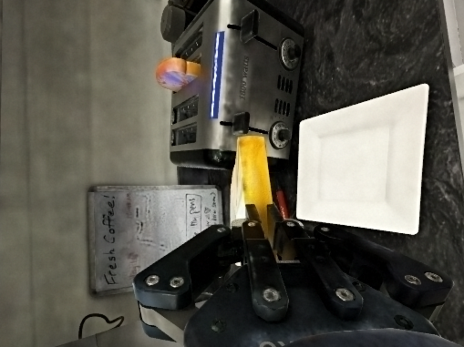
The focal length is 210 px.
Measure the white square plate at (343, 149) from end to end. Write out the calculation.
True span ≈ 18.1 cm
Opposite edges: (355, 226), (364, 102)
Span in pixels = √((364 - 355)² + (226 - 102)²) = 124 px
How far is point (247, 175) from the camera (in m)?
0.167
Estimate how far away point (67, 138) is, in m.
0.542
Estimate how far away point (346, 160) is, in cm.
33.9
